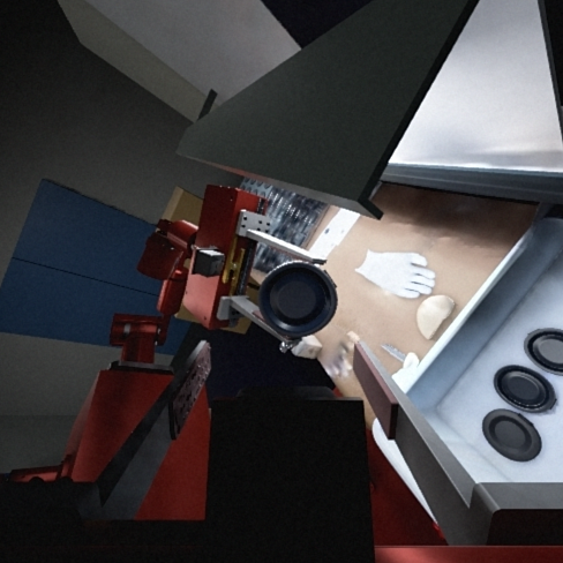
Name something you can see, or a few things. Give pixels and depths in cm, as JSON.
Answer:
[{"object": "white cotton glove", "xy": [377, 267], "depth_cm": 64.1}, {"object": "dark round container", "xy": [292, 303], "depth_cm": 20.9}]

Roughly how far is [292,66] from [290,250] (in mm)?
135

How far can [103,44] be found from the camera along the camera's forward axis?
940 mm

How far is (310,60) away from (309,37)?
34.8cm

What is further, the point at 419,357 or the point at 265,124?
the point at 419,357

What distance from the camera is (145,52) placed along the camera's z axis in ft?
2.697

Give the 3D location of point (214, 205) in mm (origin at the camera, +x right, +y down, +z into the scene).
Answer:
(-80, -92, 279)

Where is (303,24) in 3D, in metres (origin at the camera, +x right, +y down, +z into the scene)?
(0.034, -0.402, 0.352)

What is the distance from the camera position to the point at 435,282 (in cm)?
52.8

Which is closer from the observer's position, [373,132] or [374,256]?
[373,132]

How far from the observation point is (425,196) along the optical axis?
60.6cm

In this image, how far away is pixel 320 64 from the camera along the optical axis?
0.130 metres

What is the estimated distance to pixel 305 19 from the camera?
34.1cm

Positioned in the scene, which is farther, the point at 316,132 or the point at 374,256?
the point at 374,256

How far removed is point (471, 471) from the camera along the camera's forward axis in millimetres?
379

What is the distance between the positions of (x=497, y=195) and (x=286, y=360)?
1827 millimetres

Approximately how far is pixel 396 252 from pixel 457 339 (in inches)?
11.45

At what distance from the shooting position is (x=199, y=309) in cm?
29.9
